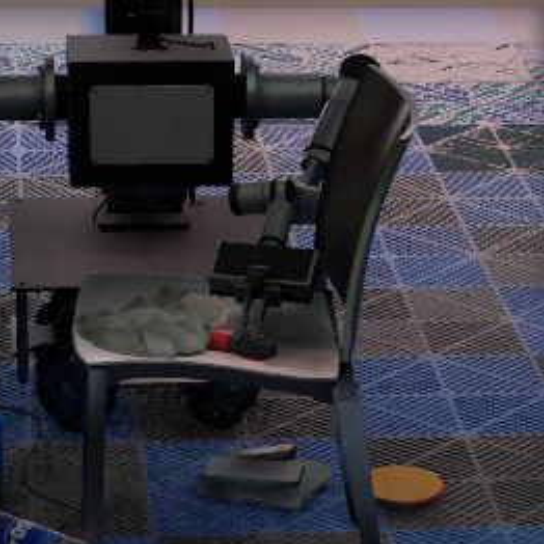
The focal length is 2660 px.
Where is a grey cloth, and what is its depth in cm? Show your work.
Location: (169, 310)
Opposite edges: (75, 319), (232, 319)
Apparent size = 232 - 75 = 157 px
True size ≈ 24.7 cm
Distance from the camera = focal length * true size / apparent size = 2660 * 24.7 / 157 = 418.5 cm
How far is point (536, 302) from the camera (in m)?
5.578
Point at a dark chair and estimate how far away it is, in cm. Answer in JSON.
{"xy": [343, 223], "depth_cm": 423.3}
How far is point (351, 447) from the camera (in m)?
4.021
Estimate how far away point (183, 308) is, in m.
4.085
